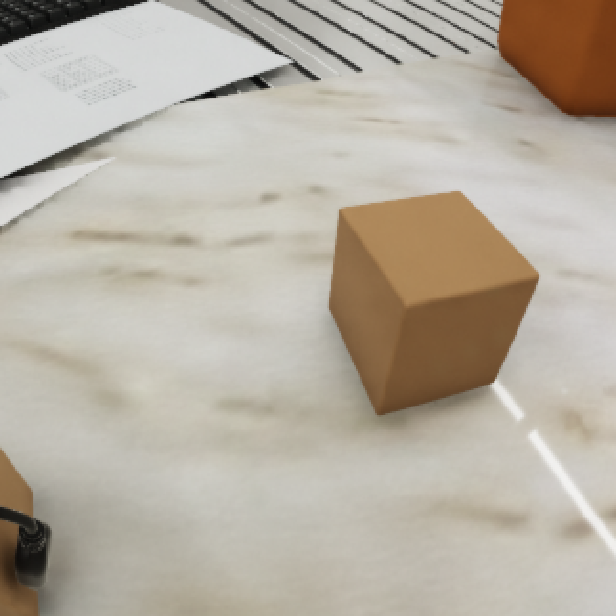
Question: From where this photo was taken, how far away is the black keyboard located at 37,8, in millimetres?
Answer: 440

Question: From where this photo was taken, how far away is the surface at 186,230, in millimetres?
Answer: 272

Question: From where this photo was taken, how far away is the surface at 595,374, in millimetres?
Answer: 235

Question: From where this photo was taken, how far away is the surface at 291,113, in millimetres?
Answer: 352

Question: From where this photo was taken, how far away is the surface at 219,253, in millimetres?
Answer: 263

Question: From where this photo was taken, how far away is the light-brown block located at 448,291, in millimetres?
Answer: 175

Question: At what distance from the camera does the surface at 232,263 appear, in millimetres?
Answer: 259

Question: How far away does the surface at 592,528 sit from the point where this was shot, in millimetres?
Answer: 187

